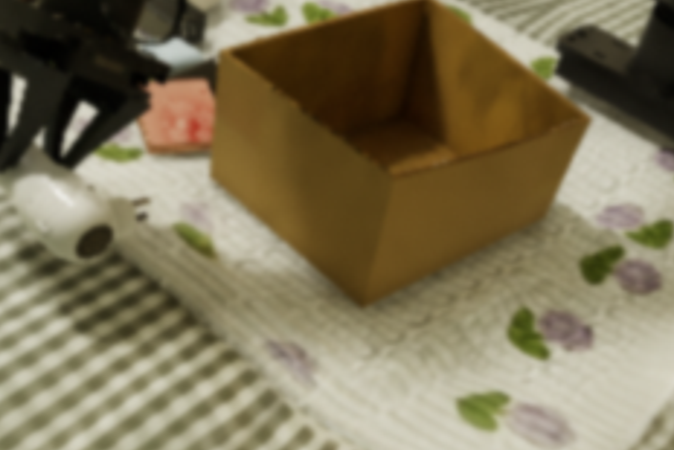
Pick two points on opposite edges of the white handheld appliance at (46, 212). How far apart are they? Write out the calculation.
Physical size ~ 4.5 cm
Edges: (35, 236), (67, 168)
Size in the image = sqrt((67 - 35)**2 + (236 - 168)**2) = 75 px
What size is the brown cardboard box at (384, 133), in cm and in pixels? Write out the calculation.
Physical size ~ 23.8 cm
Edges: (271, 34), (504, 238)
Size in the image = sqrt((504 - 271)**2 + (238 - 34)**2) = 310 px
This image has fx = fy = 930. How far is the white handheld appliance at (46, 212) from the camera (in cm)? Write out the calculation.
Distance = focal length * physical size / size in the image = 930 * 4.5 / 75 = 55.8 cm
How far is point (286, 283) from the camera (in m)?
0.666
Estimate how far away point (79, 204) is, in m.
0.537
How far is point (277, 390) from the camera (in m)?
0.576
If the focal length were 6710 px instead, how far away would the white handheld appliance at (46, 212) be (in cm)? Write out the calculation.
Distance = focal length * physical size / size in the image = 6710 * 4.5 / 75 = 402.6 cm
